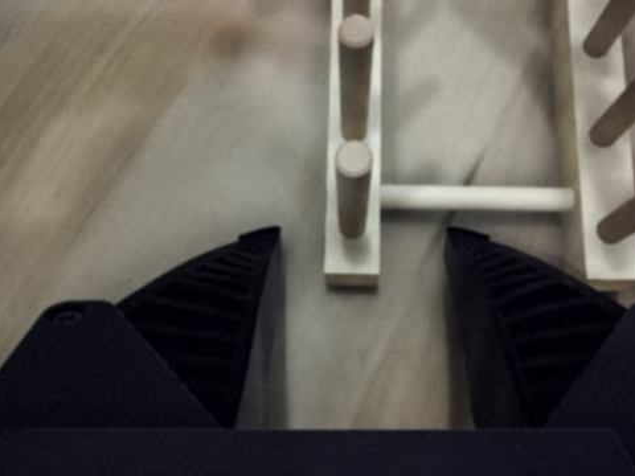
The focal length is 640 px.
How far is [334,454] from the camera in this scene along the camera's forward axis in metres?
0.070

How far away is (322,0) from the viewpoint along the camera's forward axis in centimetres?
20.1

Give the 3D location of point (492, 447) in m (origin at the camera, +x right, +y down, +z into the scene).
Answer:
(0.019, 0.023, 0.071)

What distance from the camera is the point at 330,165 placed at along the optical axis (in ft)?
0.558

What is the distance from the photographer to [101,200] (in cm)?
18.9

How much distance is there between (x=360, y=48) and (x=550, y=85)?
3.62 inches

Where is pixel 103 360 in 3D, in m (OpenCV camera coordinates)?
(-0.036, 0.021, 0.110)

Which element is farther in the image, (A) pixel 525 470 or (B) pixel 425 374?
(B) pixel 425 374

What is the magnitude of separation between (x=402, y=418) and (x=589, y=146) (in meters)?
0.088

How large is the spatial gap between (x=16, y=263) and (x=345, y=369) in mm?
98

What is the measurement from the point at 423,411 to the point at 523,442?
10.2 centimetres

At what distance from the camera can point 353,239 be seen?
16.5 cm

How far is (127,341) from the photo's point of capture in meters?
0.115

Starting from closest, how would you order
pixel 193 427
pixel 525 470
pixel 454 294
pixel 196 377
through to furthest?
pixel 525 470 → pixel 193 427 → pixel 196 377 → pixel 454 294

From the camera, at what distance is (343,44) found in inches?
4.90

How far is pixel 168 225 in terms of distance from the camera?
0.186 meters

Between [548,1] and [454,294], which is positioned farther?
[548,1]
